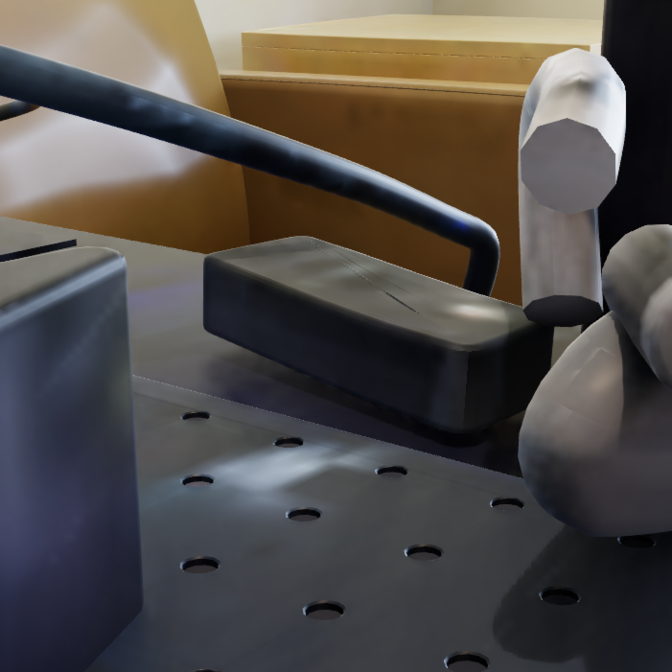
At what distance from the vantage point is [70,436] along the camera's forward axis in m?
0.173

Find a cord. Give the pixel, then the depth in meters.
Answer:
(14, 111), 0.493 meters

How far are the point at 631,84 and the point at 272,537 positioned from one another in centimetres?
13.9

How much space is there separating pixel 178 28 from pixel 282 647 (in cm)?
146.0

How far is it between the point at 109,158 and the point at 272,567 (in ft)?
4.174

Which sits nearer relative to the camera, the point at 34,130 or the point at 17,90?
the point at 17,90

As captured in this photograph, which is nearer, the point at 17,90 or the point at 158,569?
the point at 158,569

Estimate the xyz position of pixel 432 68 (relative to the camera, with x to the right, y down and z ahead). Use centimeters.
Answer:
(12.2, -33.5, 171.1)

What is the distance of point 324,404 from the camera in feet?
1.071

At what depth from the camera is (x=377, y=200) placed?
0.422 m

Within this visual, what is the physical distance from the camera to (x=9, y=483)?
159 millimetres

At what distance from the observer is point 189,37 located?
5.235 ft

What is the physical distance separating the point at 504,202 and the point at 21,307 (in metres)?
1.337

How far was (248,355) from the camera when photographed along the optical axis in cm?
36.6

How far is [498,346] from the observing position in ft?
0.970

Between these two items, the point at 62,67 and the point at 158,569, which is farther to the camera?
the point at 62,67

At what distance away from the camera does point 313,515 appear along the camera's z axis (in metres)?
0.236

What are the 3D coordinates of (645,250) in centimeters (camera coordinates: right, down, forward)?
(4.2, -1.1, 18.0)
